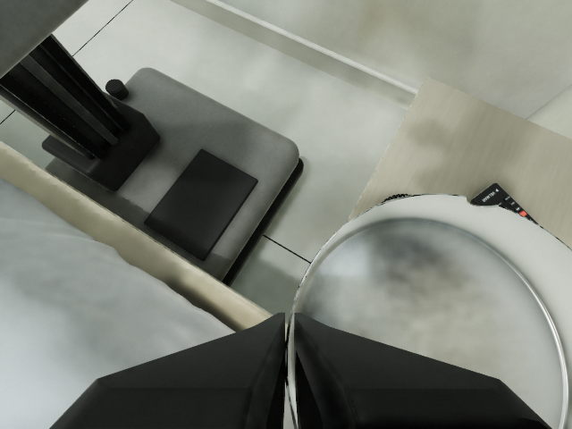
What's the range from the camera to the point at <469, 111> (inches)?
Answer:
Roughly 17.1 inches
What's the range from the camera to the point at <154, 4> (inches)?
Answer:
Roughly 40.0 inches
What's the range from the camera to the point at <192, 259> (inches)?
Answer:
Roughly 20.7 inches
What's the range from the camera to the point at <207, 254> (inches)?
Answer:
Roughly 20.6 inches
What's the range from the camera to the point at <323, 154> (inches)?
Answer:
Roughly 32.6 inches
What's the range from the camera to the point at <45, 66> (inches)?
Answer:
Roughly 14.2 inches
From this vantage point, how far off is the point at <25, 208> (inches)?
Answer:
Roughly 14.3 inches
